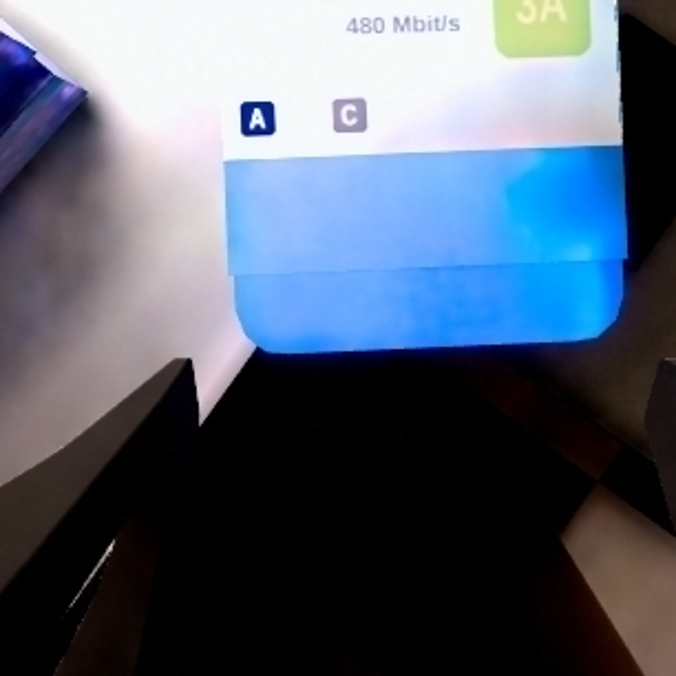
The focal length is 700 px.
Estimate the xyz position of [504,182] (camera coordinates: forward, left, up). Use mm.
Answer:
(119, -29, 28)

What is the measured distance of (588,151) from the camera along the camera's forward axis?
118 mm

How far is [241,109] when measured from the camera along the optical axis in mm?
116

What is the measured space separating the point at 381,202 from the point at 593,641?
60.2 cm

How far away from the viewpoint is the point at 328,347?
123 millimetres

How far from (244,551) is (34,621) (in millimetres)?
432

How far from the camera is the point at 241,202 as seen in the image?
11.9 centimetres

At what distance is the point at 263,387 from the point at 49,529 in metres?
0.72

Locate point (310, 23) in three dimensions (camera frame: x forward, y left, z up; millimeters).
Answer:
(114, 5, 55)

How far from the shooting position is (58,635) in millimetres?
681

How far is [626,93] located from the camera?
0.62m

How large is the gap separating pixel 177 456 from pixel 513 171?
0.07 m

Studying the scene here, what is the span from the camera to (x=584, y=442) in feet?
2.95

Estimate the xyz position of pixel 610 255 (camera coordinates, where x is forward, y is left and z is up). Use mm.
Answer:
(121, -48, 15)

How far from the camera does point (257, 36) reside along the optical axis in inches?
4.50

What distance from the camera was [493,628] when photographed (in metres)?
0.56

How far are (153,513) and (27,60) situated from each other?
10.3 cm
